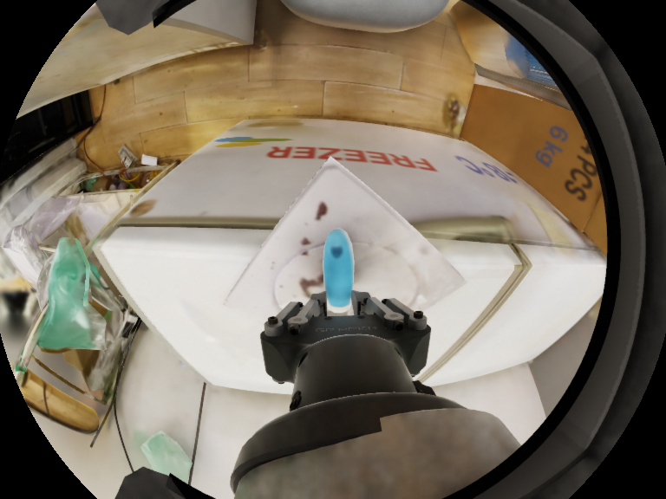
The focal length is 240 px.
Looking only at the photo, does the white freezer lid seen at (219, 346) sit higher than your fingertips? No.
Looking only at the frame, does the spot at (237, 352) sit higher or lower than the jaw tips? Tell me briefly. The spot at (237, 352) is lower in the frame.
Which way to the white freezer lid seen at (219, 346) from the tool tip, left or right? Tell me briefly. Confirmed: left.
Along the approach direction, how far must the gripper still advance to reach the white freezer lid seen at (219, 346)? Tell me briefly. Estimated 11.1 cm.
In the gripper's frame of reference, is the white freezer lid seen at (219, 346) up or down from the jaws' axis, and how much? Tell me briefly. A correction of 14.1 cm down.
